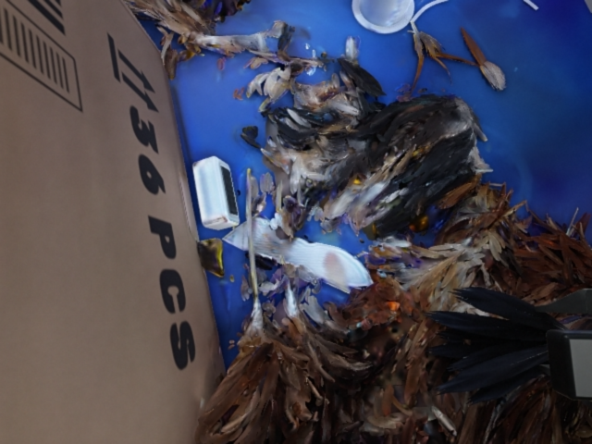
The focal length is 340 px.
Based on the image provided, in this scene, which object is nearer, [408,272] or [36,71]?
[36,71]

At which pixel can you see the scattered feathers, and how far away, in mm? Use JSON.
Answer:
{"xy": [290, 136], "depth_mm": 469}

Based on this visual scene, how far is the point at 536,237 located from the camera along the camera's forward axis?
432 millimetres

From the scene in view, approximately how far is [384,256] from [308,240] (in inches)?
4.01

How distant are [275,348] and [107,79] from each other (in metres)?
0.323

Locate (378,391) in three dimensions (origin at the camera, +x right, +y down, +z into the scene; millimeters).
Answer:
(95, 195, 395)

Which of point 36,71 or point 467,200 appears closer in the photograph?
point 36,71

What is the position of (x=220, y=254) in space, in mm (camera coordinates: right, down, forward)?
(-100, 44, 456)

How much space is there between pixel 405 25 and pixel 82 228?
516mm

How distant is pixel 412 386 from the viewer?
0.383 meters

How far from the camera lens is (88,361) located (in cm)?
20.2

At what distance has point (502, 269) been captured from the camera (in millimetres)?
425

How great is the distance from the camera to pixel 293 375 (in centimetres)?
35.6

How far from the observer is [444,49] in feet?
1.653

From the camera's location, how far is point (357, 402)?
0.404m

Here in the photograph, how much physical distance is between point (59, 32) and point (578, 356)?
435 millimetres

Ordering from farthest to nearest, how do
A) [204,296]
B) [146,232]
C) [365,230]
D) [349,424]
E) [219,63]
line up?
[219,63], [365,230], [204,296], [349,424], [146,232]

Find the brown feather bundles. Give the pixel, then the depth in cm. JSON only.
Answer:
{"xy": [344, 352], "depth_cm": 39.7}

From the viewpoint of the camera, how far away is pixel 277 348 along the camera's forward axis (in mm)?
376
